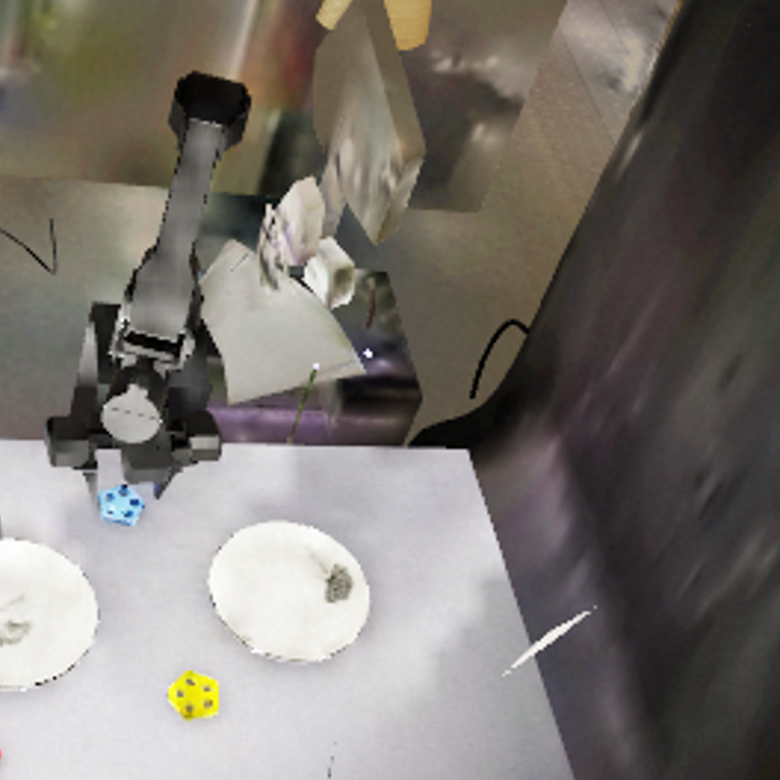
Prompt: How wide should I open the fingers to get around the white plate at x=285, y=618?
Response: Approximately 0.18 meters.

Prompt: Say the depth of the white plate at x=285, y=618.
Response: Depth: 1.61 meters.

